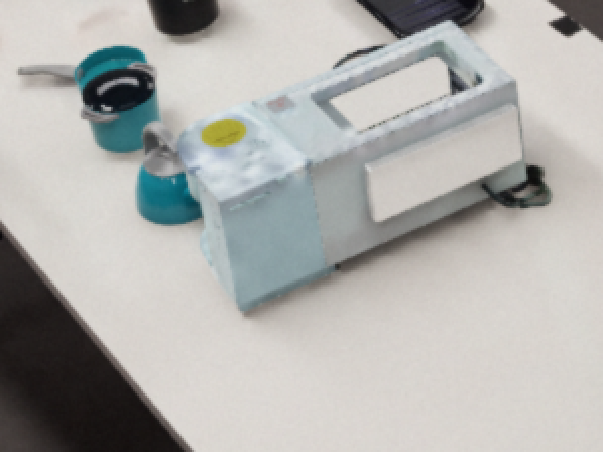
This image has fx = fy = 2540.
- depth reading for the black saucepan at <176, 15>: 12.9 ft
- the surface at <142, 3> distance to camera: 13.3 ft
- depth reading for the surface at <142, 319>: 11.3 ft
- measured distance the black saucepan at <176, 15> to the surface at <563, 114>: 2.1 ft
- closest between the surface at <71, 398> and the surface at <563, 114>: the surface at <563, 114>
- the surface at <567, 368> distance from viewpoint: 10.7 ft
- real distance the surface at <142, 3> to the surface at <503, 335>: 3.4 ft
